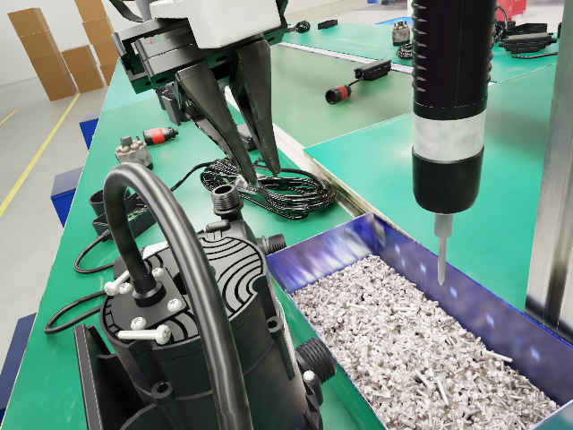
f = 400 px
The pump cable at (x=234, y=410) or the point at (x=372, y=311), which one's closer?
Answer:
the pump cable at (x=234, y=410)
The point at (x=188, y=113) or the point at (x=47, y=381), which one's closer?
Answer:
the point at (x=188, y=113)
The point at (x=347, y=401) or the point at (x=195, y=198), which one's closer?
Answer:
the point at (x=347, y=401)
